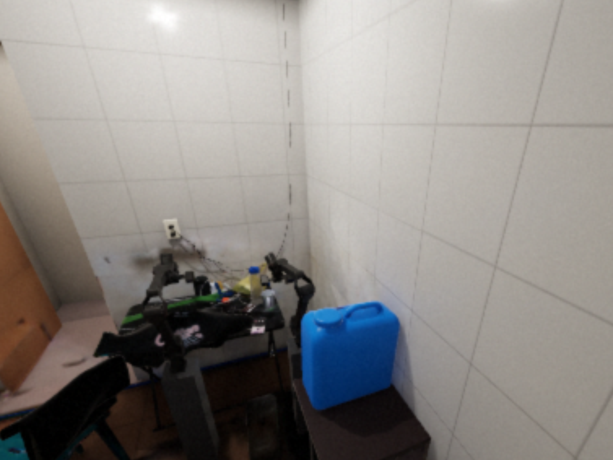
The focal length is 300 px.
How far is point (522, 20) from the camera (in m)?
0.57
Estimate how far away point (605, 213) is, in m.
0.50
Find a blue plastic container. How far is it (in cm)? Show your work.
Pixel: (337, 353)
Opposite edges: (302, 362), (396, 346)
Apparent size = sqrt((396 - 302)^2 + (362 - 346)^2) = 95 px
Real size: about 37.6 cm
Distance from the camera = focal length * real size / apparent size = 300 * 37.6 / 95 = 118.7 cm
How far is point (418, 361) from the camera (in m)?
1.12
